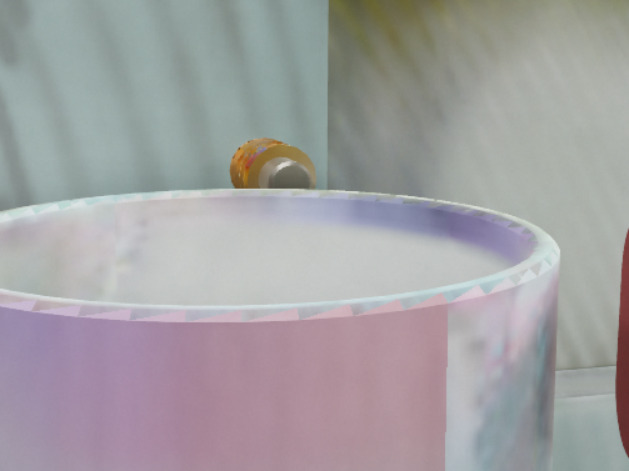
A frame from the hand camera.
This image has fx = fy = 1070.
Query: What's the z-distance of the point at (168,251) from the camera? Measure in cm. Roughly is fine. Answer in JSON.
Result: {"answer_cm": 19}
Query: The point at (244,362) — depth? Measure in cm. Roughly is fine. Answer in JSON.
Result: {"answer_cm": 11}
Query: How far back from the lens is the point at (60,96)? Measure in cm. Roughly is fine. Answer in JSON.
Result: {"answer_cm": 22}
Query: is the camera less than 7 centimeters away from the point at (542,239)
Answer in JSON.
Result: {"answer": false}
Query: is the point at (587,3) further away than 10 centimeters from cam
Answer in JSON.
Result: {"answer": true}
